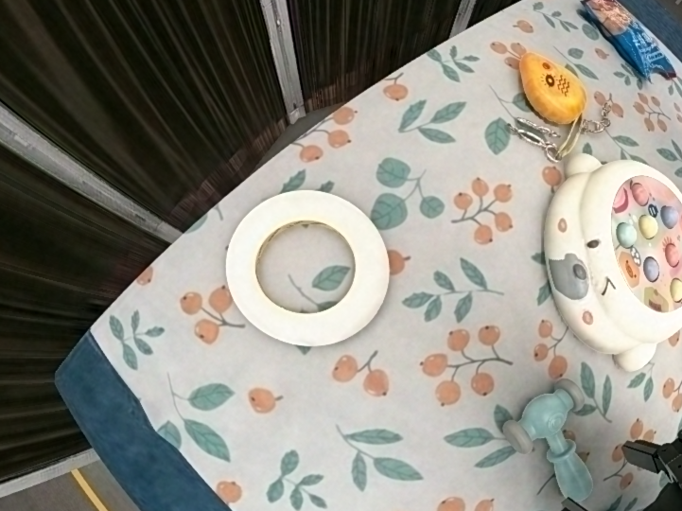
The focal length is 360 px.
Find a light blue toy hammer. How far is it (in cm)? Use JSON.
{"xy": [553, 416], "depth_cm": 23.9}
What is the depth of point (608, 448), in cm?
26.9
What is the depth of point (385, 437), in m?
0.267
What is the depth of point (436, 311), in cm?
29.2
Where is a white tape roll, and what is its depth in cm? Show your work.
Location: (268, 224)
Edge pixels: (250, 211), (365, 325)
Span in pixels = sqrt((365 - 250)^2 + (325 - 211)^2) = 162 px
Physical span: about 13.5 cm
Depth = focal length * physical span / span in pixels = 360 * 13.5 / 162 = 30.0 cm
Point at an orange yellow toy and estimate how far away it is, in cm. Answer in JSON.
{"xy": [558, 92], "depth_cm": 31.2}
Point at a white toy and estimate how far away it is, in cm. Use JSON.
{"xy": [615, 272], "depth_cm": 25.8}
